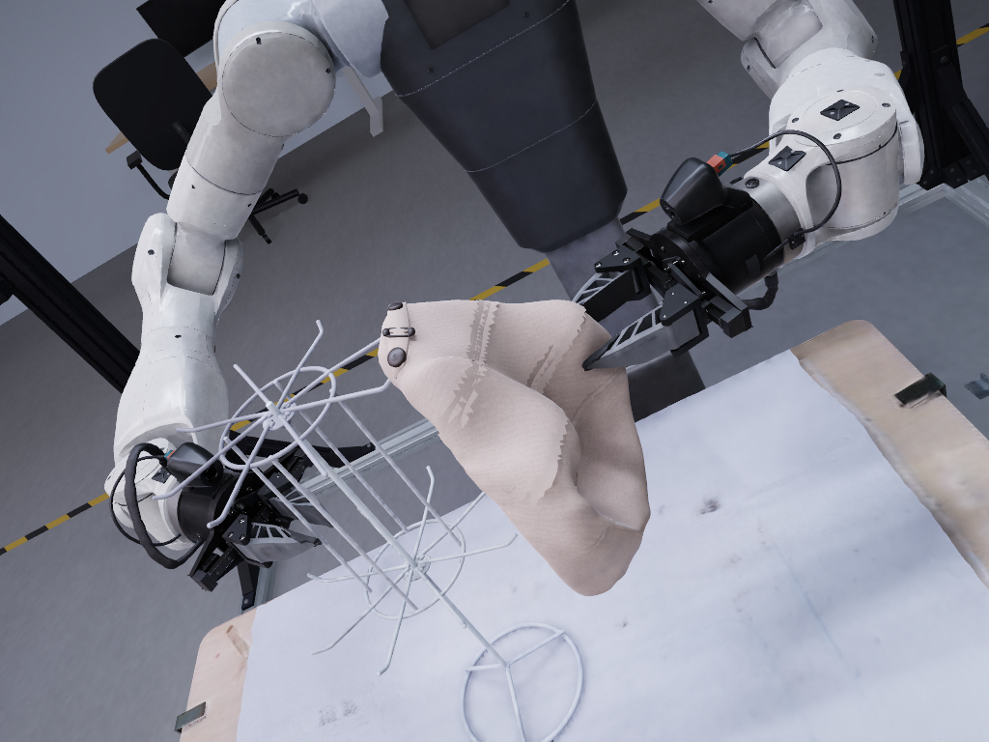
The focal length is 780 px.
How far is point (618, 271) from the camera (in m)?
0.611
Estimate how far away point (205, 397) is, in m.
0.837
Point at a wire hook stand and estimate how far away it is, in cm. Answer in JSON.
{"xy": [272, 419], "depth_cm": 57.9}
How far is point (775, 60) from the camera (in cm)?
82.5
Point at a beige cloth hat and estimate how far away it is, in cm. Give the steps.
Pixel: (596, 495)
Edges: (453, 300), (643, 532)
Size in pixels = √((643 - 453)² + (532 - 300)²) = 300 px
True size ≈ 21.0 cm
Distance = focal length · true size / size in pixels = 780 · 21.0 / 300 = 54.6 cm
